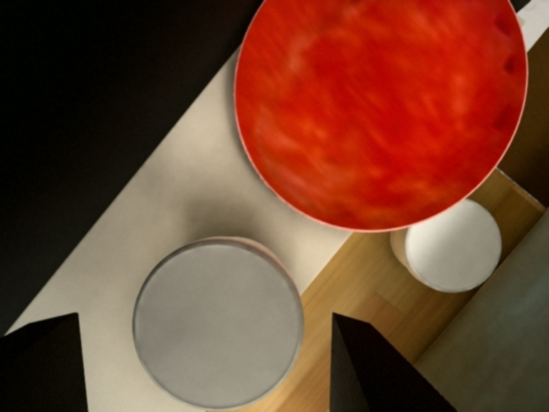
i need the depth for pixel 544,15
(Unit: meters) 0.266 m.
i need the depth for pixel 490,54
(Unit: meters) 0.125 m.
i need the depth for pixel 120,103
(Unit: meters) 0.094 m.
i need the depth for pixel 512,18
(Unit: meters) 0.120 m.
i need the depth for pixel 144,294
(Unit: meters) 0.096 m.
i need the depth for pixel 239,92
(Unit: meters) 0.122 m.
